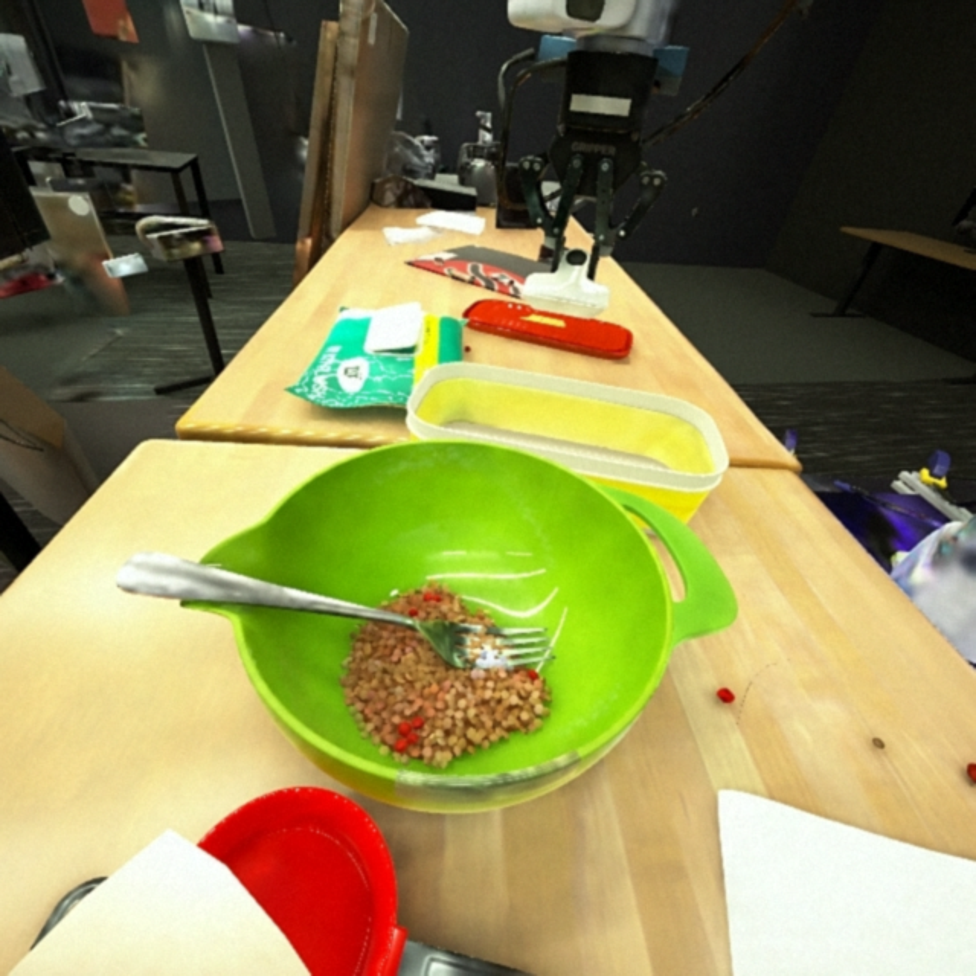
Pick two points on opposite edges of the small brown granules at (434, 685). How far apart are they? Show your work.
Actual span ~ 8.5 cm
Edges: (372, 737), (498, 634)
Span in the image = sqrt((498 - 372)**2 + (737 - 634)**2) = 163 px
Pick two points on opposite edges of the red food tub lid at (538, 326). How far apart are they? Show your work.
Actual span ~ 24.6 cm
Edges: (465, 310), (631, 346)
Span in the image = sqrt((631 - 465)**2 + (346 - 310)**2) = 170 px
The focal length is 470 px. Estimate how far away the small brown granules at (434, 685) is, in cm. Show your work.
Depth = focal length * actual span / span in the image = 470 * 8.5 / 163 = 24.5 cm
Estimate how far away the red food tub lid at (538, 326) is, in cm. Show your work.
Depth = focal length * actual span / span in the image = 470 * 24.6 / 170 = 68.0 cm
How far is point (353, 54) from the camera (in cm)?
84.8
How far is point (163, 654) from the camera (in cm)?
25.3
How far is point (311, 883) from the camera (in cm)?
18.1
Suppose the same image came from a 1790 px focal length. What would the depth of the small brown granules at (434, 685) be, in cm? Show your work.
Depth = focal length * actual span / span in the image = 1790 * 8.5 / 163 = 93.3 cm
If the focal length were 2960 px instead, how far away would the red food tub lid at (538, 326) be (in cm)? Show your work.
Depth = focal length * actual span / span in the image = 2960 * 24.6 / 170 = 428.3 cm
